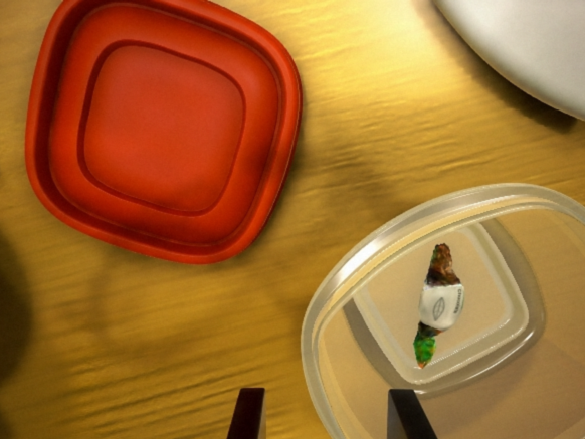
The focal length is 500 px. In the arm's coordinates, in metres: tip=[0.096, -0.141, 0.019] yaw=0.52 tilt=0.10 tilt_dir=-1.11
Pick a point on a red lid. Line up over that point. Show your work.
Red lid: at (188, 173)
Spot straight below the gripper: (321, 351)
Error right in the image ≈ -0.058 m
Error up in the image ≈ 0.057 m
Image right, in the arm's axes = (cos(yaw), sin(yaw)) = (cos(0.52), sin(0.52)) = (0.868, 0.497)
Image up, in the arm's axes = (-sin(yaw), cos(yaw)) = (-0.497, 0.868)
Move = error right × image right + error up × image up = -0.058 × (0.868, 0.497) + 0.057 × (-0.497, 0.868) = (-0.079, 0.021) m
Target = tip + move = (0.096, -0.141) + (-0.079, 0.021) = (0.017, -0.120) m
Length of the move = √((-0.079)² + 0.021²) = 0.082 m
Lined up before the move (within 0.02 m)? 0.082 ≥ 0.02, so no
